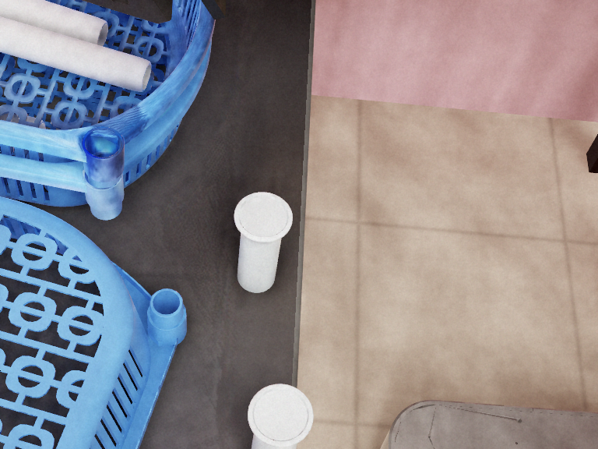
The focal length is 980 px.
<question>Along the viewing direction, how far away is the blue plastic basket at (x=186, y=37), in cm? Format: JSON</question>
<answer>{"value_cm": 61.9}</answer>
<question>how far away is the spot at (x=180, y=333) from the camera in this shot
[cm] Format: JSON</question>
<answer>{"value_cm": 53.8}</answer>
<question>Is the blue plastic tray at (x=124, y=319) at less than 100 centimeters from the camera? Format: JSON</question>
<answer>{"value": true}</answer>
<question>Judging from the image, how far is the white plastic cylinder at (x=262, y=216) from the blue plastic basket at (x=186, y=37), in cm? Format: JSON</question>
<answer>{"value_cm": 15.8}</answer>
<question>Could you tell me how far apart the spot at (x=82, y=399) and the blue plastic tray at (x=124, y=319) really are, in cm? Format: JSON</question>
<answer>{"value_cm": 4.7}</answer>
